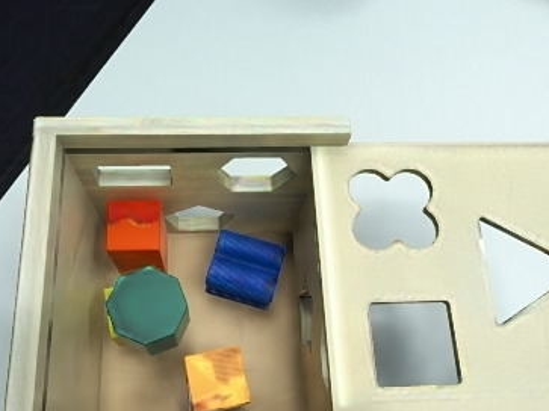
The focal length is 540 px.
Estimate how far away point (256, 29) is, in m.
0.430
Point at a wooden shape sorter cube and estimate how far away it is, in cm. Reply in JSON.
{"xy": [120, 401], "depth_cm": 31.6}
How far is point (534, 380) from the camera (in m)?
0.219
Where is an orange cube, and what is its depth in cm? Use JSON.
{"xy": [227, 383], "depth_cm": 26.6}
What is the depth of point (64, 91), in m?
1.253
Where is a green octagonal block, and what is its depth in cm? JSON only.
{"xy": [150, 290], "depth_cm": 26.8}
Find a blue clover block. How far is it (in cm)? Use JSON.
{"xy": [248, 263], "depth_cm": 31.4}
